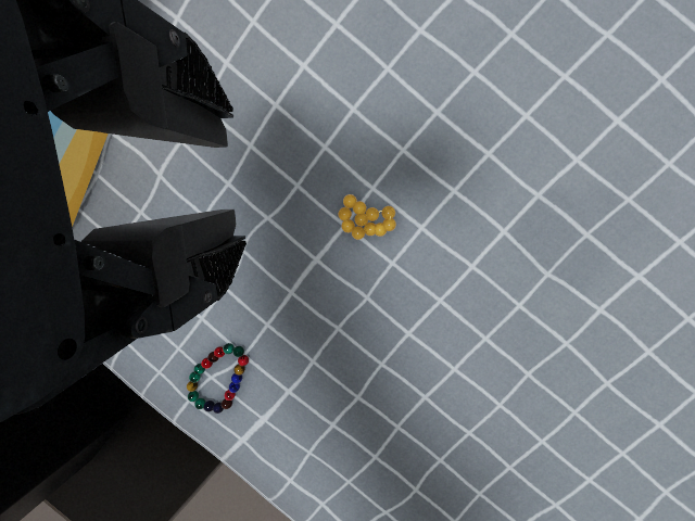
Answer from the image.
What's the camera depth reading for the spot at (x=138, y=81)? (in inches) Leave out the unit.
4
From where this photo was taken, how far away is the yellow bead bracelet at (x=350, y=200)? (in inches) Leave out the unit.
11
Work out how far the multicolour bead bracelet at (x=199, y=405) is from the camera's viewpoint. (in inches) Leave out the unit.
12
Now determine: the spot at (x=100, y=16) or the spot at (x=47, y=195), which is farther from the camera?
spot at (x=100, y=16)
